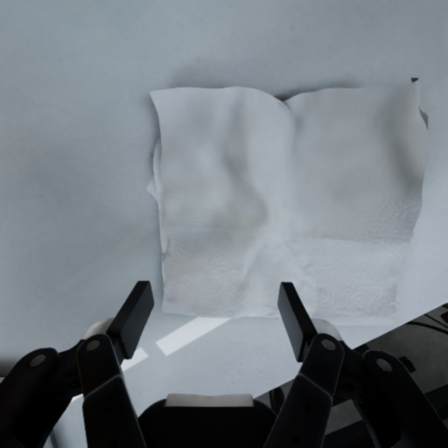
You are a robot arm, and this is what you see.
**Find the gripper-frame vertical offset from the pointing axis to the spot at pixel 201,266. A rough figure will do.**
2 cm down

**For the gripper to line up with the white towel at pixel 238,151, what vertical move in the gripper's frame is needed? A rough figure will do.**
8 cm up

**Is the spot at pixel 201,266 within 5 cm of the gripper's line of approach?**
Yes

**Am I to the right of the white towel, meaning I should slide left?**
No

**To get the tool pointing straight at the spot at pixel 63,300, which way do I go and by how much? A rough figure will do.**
18 cm left, 7 cm down

